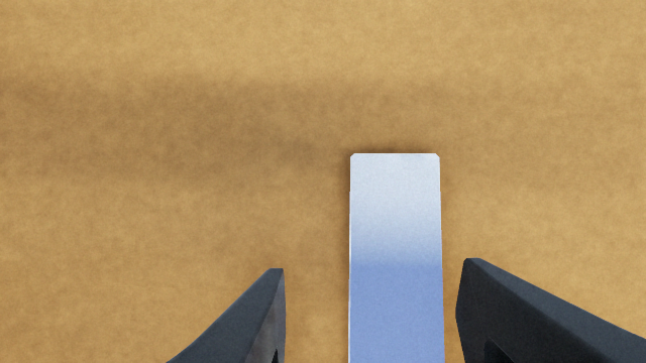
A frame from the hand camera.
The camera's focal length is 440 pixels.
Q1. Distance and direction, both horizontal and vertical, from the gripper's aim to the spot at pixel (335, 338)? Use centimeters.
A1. 0.6 cm left, 2.6 cm down

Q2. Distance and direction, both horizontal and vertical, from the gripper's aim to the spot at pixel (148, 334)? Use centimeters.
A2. 5.4 cm left, 2.8 cm down

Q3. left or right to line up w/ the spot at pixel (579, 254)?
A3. right

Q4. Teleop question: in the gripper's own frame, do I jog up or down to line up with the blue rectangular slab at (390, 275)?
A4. down

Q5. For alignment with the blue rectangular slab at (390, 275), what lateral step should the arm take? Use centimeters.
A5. 0.7 cm right

